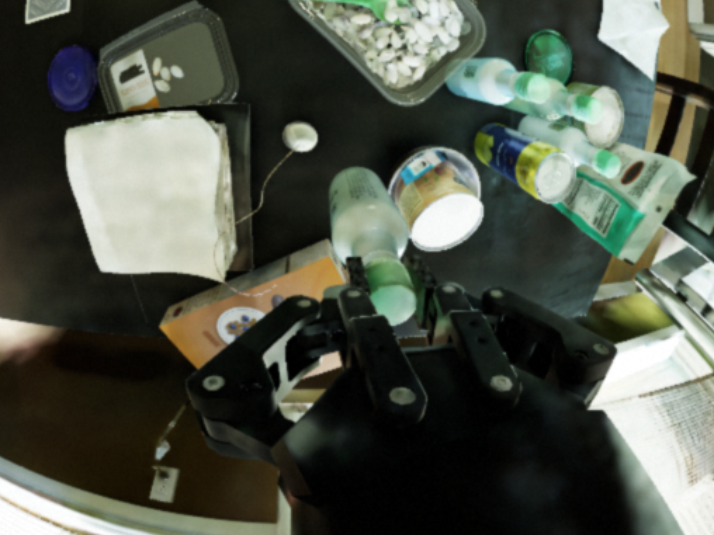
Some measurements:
- Okay, point (66,89) versus the chair at (707,247): which one's closer to the camera?
- point (66,89)
- Work out how far the loose white tissue at (631,40) is from the chair at (707,247).
- ~21.3in
- How much distance separates the camera from the loose white tissue at (631,40)?
- ~13.0in
- Compared with point (420,275), is point (144,247) farther from the camera?
- yep
- How far is point (495,10) from where the picture was taken?
- ~12.4in
